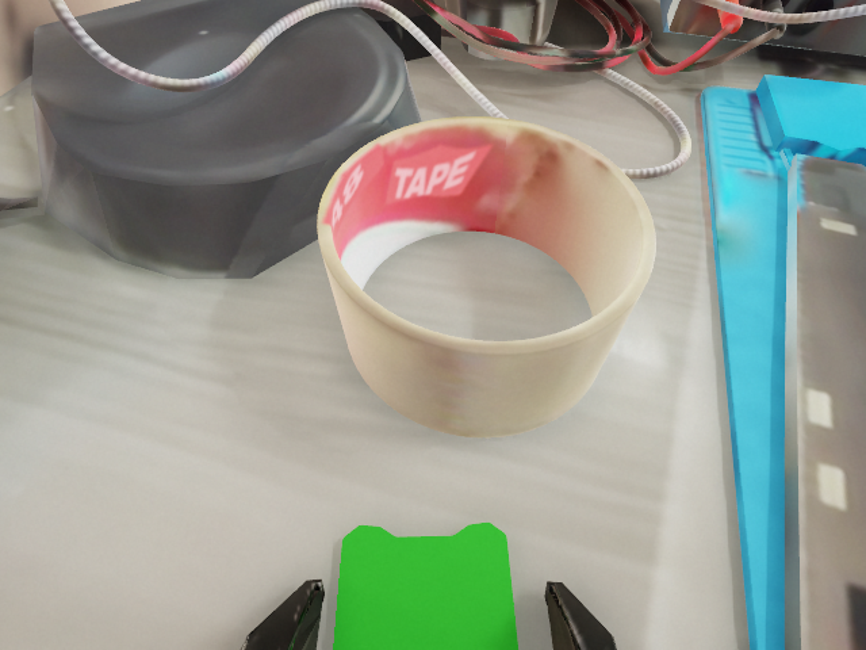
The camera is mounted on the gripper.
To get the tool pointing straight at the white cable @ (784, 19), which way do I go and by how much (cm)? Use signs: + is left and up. (-15.1, +14.5)
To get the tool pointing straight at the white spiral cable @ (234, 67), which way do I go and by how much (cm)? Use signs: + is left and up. (+7.2, +12.1)
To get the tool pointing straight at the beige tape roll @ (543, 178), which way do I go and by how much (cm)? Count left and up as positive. (-3.5, +8.5)
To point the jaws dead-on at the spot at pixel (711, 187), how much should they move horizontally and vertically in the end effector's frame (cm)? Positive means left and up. (-11.0, +7.9)
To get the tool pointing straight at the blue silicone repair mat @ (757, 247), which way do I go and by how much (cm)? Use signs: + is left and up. (-11.5, +6.1)
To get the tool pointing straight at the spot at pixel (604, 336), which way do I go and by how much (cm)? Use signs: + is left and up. (-3.8, +5.6)
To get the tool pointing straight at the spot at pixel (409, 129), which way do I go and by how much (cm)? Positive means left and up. (+0.7, +9.9)
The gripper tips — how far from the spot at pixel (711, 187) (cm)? 17.9
